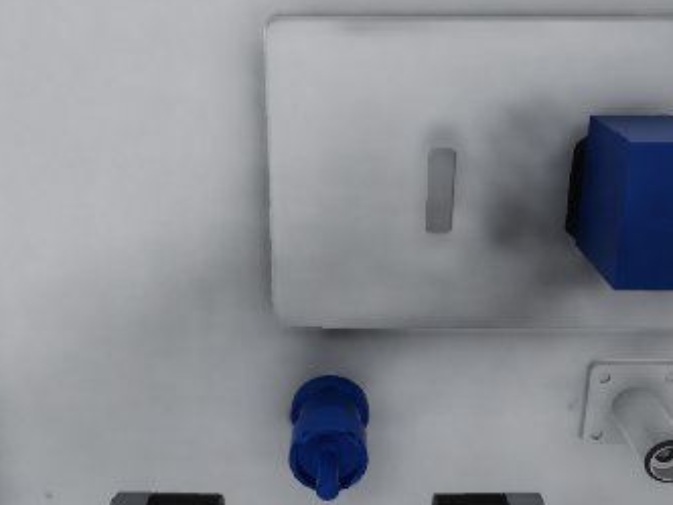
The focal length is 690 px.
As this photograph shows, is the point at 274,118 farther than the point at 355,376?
No

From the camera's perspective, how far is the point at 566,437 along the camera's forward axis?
0.14m

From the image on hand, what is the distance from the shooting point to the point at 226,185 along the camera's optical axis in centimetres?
11.7

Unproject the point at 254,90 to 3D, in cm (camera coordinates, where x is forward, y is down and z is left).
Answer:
(11.1, -2.7, 1.3)

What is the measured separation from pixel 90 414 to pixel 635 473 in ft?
0.35

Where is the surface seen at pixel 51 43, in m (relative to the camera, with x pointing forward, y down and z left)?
(0.108, -0.033, 0.045)

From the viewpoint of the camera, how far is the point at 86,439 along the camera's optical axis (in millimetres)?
138

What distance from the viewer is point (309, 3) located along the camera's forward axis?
0.344ft

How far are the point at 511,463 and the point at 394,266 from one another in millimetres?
53

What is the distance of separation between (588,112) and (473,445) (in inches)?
2.71

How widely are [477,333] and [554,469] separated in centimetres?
3.4

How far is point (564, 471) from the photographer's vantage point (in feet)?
0.46

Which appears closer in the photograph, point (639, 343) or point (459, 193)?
point (459, 193)

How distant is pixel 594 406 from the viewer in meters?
0.13

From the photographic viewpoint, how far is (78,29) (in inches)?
4.20

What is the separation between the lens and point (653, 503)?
14.3cm
